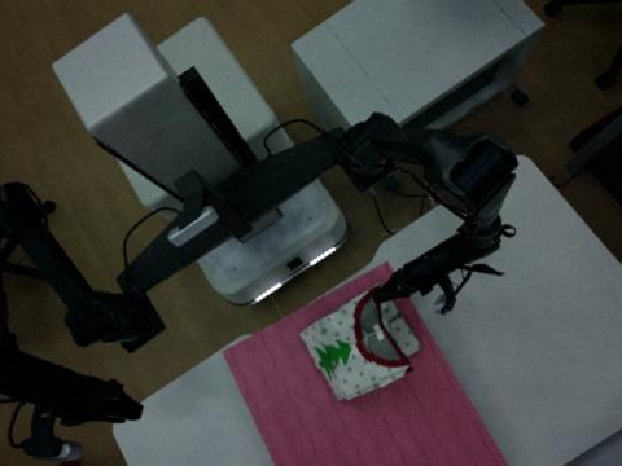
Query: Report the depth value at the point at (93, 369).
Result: about 1.99 metres
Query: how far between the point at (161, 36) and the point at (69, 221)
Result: about 0.95 metres
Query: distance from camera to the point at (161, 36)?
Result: about 2.27 metres
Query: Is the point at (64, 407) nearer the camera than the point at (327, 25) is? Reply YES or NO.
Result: YES
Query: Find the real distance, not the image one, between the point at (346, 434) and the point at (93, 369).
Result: about 1.36 metres
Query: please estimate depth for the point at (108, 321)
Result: about 0.89 metres
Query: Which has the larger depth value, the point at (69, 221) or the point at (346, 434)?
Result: the point at (69, 221)
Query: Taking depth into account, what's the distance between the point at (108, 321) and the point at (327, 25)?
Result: about 1.26 metres
